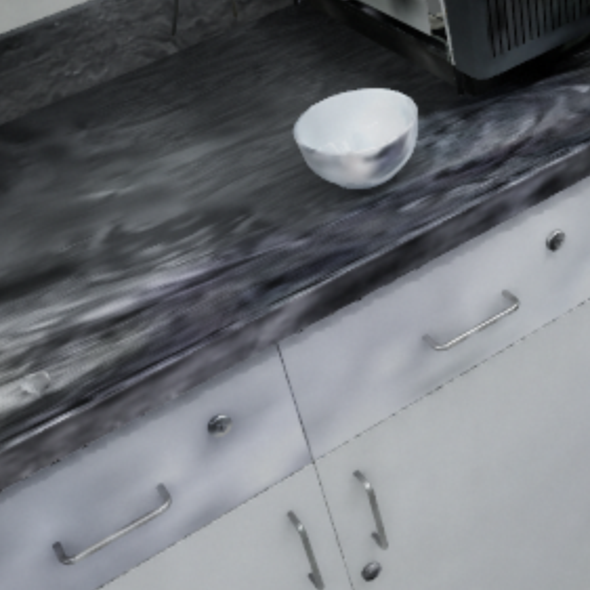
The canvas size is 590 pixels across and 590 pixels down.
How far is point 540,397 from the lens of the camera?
1228 mm

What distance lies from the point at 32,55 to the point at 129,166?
0.252 meters

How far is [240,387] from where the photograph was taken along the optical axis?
1.003 m

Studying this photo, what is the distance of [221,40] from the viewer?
57.10 inches

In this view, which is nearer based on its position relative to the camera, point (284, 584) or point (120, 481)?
point (120, 481)

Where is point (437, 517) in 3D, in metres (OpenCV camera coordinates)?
(0.166, 0.256, 1.239)

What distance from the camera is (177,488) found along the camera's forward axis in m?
1.026

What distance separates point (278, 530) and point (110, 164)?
0.456 metres

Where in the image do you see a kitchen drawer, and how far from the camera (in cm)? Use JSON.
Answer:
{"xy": [370, 336], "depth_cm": 105.1}

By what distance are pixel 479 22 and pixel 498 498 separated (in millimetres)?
568

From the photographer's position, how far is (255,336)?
97.1cm

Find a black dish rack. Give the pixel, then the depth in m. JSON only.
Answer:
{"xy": [574, 15], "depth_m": 1.124}

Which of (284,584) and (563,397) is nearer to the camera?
(284,584)

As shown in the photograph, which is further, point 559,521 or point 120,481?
point 559,521

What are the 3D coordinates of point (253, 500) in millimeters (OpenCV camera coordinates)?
(-40, 203, 1080)

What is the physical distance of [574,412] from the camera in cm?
127.3

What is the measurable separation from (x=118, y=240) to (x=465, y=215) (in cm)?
35.8

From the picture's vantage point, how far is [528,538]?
1350mm

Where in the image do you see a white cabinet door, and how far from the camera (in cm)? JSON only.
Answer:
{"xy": [521, 494], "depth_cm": 129.9}

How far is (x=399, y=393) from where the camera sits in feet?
3.642
